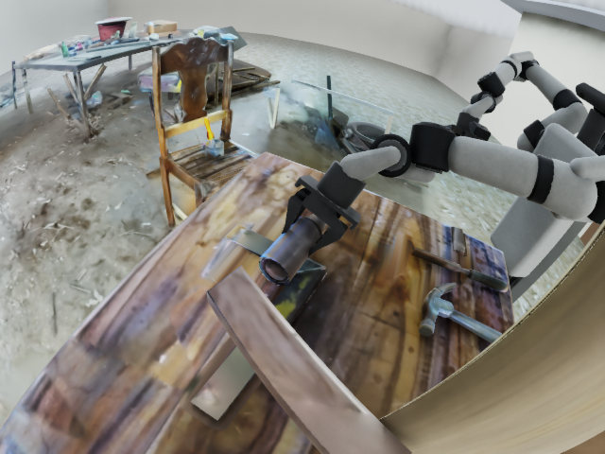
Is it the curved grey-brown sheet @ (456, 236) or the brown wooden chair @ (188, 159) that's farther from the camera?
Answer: The brown wooden chair.
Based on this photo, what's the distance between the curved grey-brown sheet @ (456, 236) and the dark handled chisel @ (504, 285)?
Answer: Roughly 16.8 cm.
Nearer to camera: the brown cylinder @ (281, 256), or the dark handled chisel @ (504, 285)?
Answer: The brown cylinder.
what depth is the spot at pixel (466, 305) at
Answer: Roughly 47.5 cm.
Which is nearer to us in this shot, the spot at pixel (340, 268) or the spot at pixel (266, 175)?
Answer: The spot at pixel (340, 268).
